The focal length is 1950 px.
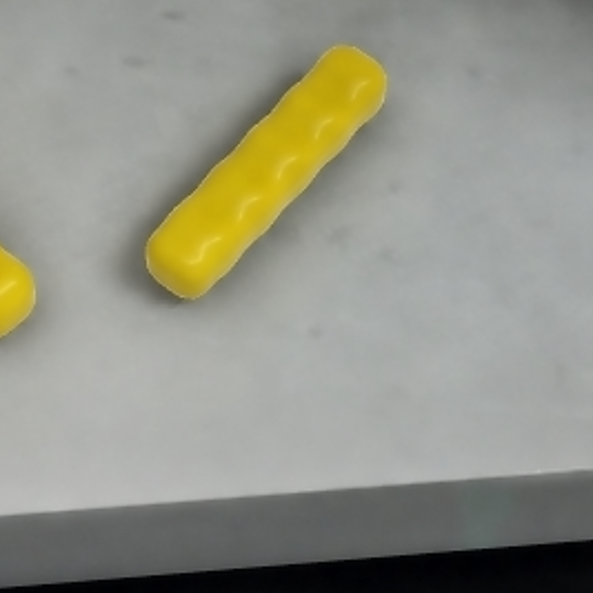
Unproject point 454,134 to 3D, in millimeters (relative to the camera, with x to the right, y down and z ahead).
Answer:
(26, -27, 327)

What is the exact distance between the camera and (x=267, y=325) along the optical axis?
307 mm

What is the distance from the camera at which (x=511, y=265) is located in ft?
1.034

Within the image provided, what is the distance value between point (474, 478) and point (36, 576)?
7.2 cm

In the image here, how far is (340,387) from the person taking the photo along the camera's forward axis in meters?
0.303

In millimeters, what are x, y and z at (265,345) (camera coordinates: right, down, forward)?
(-5, 8, 305)

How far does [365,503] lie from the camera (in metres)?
0.301

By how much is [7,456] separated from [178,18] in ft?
0.283

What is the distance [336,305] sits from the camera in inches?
12.19

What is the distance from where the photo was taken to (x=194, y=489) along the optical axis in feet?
0.960

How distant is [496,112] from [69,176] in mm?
73

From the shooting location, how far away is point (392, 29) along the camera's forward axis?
337mm

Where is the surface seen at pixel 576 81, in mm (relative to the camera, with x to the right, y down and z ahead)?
(48, -37, 334)

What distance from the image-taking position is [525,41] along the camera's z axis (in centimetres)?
33.7

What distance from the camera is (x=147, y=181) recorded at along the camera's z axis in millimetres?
319
